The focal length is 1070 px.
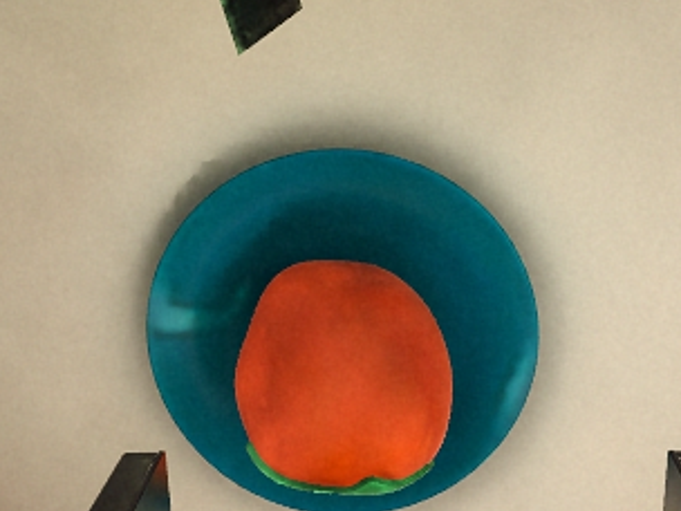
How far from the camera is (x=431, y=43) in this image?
25.7 centimetres

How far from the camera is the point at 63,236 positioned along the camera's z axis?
27.6 centimetres

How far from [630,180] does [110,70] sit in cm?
13.0

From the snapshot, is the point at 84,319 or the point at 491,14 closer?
the point at 491,14

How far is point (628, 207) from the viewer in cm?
26.7

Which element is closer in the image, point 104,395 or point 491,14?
point 491,14

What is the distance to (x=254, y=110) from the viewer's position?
10.41 inches

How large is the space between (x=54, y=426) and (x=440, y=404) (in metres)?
0.11

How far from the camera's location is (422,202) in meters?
0.26

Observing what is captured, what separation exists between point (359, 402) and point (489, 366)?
0.05m

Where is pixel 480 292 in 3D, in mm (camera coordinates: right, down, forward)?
(35, 9, 265)

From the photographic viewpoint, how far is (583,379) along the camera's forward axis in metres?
0.28

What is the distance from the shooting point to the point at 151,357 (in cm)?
27.3

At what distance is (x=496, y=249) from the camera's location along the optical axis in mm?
260

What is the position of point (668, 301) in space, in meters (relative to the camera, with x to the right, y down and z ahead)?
(0.086, 0.012, 0.274)

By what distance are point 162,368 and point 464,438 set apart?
8.0 centimetres
